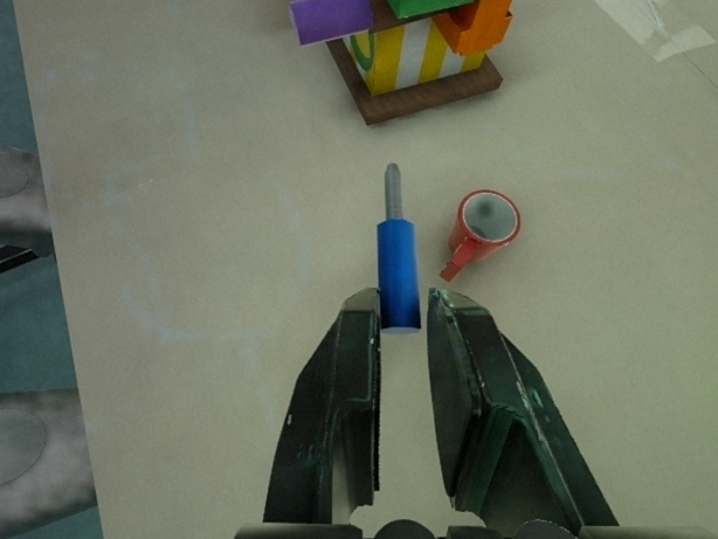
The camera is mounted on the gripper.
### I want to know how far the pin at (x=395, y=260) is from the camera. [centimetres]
10.2

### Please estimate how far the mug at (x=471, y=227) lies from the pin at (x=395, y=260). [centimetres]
8.9

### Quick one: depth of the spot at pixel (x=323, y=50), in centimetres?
21.8

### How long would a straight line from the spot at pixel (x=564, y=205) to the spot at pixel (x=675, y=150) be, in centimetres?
8.6

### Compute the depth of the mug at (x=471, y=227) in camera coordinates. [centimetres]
17.5

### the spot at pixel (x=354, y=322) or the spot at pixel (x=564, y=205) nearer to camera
spot at pixel (x=354, y=322)

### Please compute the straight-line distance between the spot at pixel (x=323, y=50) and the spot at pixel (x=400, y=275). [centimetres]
18.7

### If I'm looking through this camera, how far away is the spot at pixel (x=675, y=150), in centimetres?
20.2

